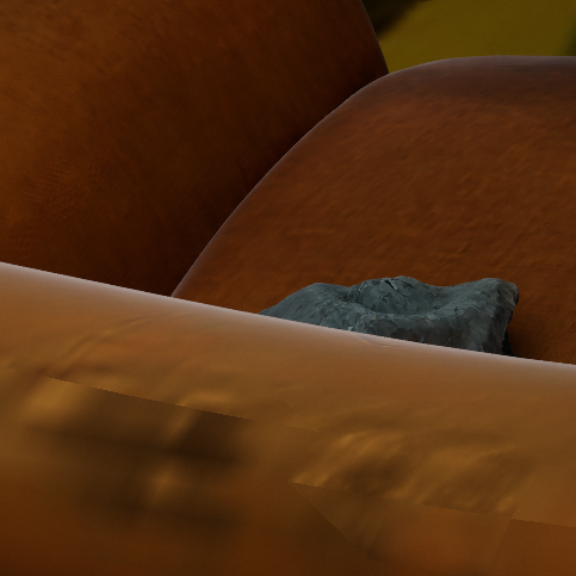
(1) Depth of the spot at pixel (230, 105) from the viewer?
Solution: I'd say 6.0 feet.
(2) Depth of the spot at pixel (547, 359) from the viewer?
Solution: I'd say 5.0 feet.
(3) Depth of the spot at pixel (391, 78) from the viewer?
Solution: I'd say 6.2 feet.
(4) Depth of the spot at pixel (429, 143) from the viewer?
Solution: I'd say 5.7 feet.
(5) Depth of the spot at pixel (333, 130) from the viewer?
Solution: I'd say 6.0 feet.
